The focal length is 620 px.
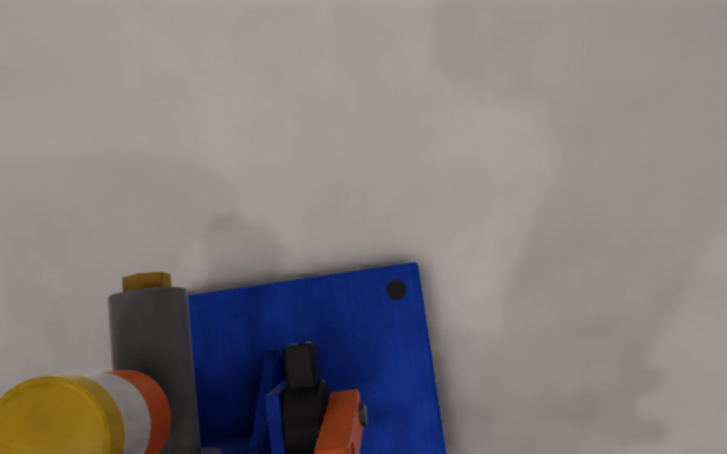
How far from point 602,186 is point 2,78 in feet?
0.903

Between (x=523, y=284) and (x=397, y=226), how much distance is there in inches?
2.23

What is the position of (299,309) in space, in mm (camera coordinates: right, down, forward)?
(-26, 33, 253)

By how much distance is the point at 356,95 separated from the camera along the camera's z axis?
0.892ft

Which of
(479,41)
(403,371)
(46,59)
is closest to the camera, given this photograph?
(403,371)

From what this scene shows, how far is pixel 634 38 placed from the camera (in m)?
0.261

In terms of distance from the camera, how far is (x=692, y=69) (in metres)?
0.257

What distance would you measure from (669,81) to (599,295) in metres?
0.094

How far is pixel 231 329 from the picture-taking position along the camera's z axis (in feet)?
0.836

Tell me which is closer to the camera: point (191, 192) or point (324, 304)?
point (324, 304)

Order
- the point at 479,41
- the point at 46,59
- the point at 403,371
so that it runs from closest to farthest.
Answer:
the point at 403,371 < the point at 479,41 < the point at 46,59

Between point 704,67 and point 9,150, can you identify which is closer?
point 704,67

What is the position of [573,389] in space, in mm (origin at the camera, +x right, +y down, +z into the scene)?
(83, 64, 246)

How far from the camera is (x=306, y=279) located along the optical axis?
0.254 metres

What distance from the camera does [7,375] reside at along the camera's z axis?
0.273m

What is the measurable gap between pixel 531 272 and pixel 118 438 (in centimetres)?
17.1

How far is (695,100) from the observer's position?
0.255 metres

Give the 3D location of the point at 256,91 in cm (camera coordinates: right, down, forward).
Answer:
(-4.8, -6.0, 27.7)

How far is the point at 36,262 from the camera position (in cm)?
27.9

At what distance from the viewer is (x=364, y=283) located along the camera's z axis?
0.251 meters

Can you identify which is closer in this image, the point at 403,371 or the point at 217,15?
the point at 403,371

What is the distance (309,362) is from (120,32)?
0.604 ft

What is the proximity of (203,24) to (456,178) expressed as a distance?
13.5 cm
